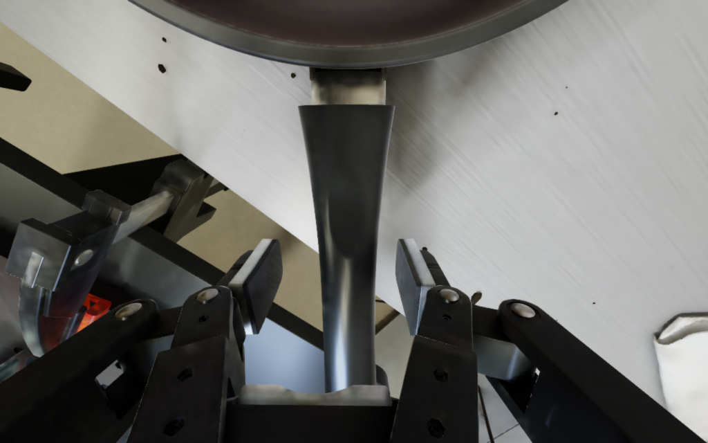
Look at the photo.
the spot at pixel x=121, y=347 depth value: 6.1 centimetres
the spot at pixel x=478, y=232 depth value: 18.3 centimetres
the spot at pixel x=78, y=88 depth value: 96.6 centimetres
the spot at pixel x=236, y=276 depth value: 8.6 centimetres
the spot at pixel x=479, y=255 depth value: 19.0 centimetres
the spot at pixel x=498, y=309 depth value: 6.9 centimetres
